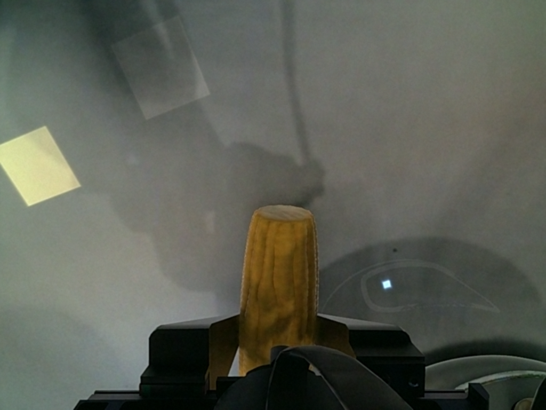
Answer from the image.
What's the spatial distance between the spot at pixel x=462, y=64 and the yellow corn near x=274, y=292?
roughly 7.4 inches
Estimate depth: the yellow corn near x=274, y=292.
roughly 6.0 inches
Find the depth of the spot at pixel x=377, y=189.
roughly 7.8 inches
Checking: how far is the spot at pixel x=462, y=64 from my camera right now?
roughly 6.8 inches
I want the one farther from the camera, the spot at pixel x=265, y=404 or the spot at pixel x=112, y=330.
the spot at pixel x=112, y=330
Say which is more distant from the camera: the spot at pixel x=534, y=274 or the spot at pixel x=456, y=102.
the spot at pixel x=534, y=274
